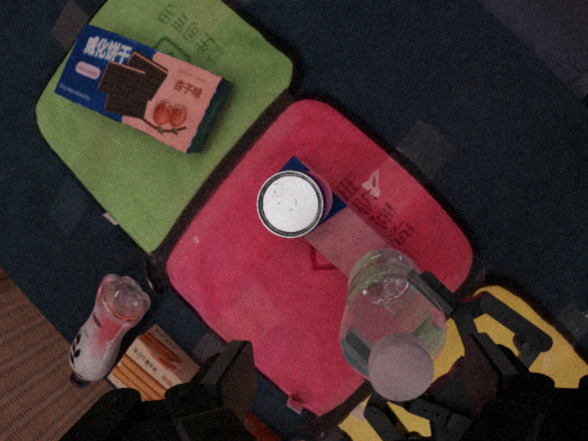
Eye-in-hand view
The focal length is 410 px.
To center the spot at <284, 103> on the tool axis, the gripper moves 0.081 meters to the left and 0.151 meters up.
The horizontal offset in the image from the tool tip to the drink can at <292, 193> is 0.049 meters to the left.
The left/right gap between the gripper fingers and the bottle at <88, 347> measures 0.331 meters to the left.
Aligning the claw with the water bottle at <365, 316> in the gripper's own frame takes 0.004 meters to the right and 0.012 meters down.
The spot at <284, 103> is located 0.363 meters from the end effector's fingertips.
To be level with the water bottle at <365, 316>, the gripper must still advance 0.084 meters.
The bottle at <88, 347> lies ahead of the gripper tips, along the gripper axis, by 0.262 meters.
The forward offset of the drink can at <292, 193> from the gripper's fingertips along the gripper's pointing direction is 0.171 meters.
